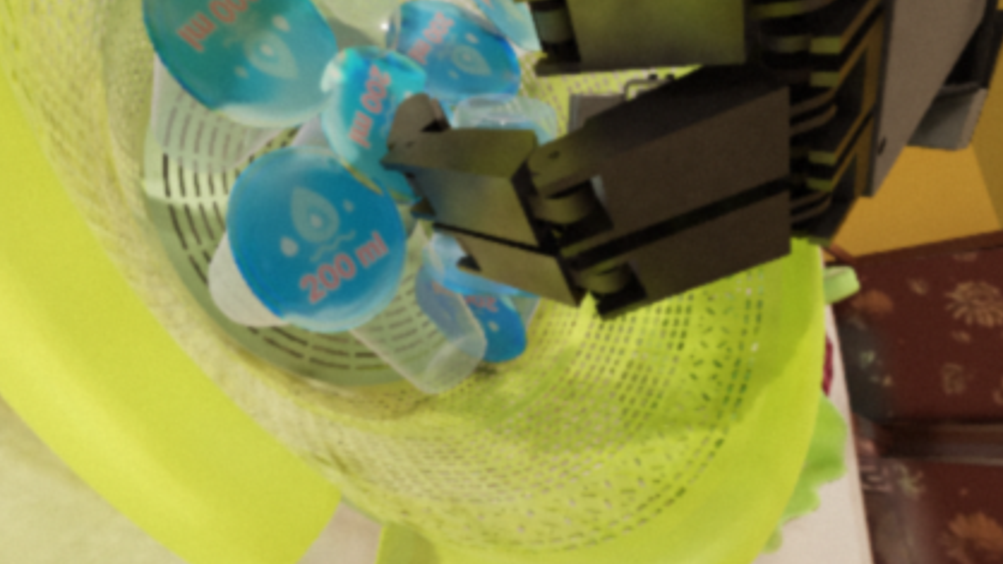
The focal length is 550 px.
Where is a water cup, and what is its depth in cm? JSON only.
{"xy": [281, 260], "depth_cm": 18.7}
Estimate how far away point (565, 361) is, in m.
0.283
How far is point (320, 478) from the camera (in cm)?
9.1
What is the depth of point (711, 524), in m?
0.159
